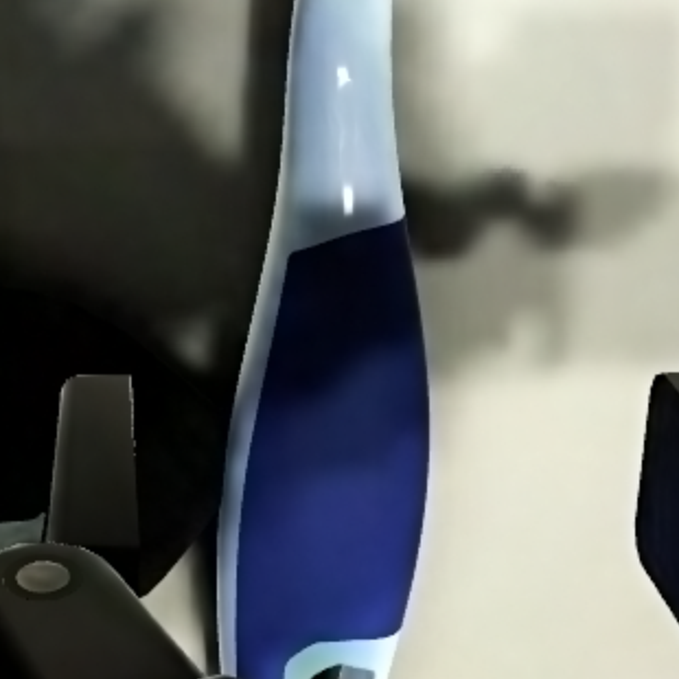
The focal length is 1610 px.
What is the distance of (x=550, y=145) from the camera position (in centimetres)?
23.4

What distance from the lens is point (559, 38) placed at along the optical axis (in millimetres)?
228

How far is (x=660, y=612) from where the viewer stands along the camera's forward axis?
0.270 meters

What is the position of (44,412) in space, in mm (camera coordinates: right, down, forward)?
(-41, 10, 222)

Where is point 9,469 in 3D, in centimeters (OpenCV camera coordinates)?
(-4.7, 1.8, 22.6)

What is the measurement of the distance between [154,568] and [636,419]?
7.8 cm

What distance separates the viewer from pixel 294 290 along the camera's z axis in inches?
8.26

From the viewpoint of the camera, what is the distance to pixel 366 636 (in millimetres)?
231

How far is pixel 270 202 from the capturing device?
0.758 ft

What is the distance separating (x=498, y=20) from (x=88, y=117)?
0.193 ft

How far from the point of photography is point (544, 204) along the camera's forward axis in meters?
0.238

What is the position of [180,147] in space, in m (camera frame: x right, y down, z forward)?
(-0.022, -0.027, 0.226)

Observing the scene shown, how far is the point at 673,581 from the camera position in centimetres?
16.6

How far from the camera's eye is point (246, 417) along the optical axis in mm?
218
